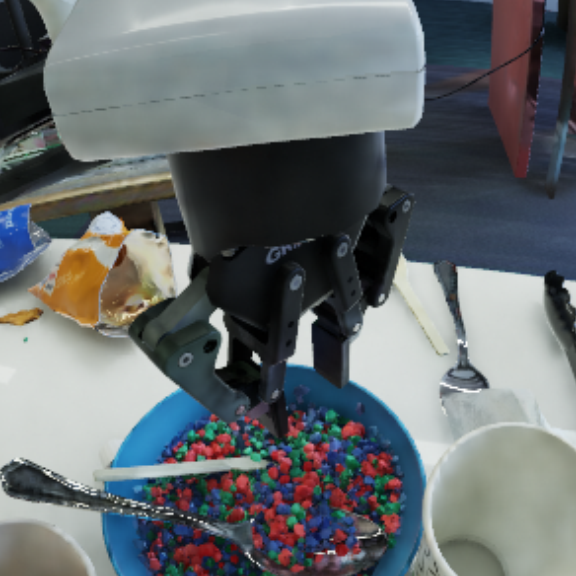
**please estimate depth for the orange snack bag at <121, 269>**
Estimated at 50.9cm.

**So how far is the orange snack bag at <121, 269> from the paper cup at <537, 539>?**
About 44.7cm apart.

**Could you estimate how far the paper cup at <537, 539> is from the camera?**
Approximately 22.4cm.

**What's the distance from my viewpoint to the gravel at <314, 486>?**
That's 27.0cm.

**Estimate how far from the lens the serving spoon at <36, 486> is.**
About 23.6cm.

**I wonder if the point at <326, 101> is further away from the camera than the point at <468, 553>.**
No

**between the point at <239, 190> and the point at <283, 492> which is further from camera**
Probably the point at <283, 492>.

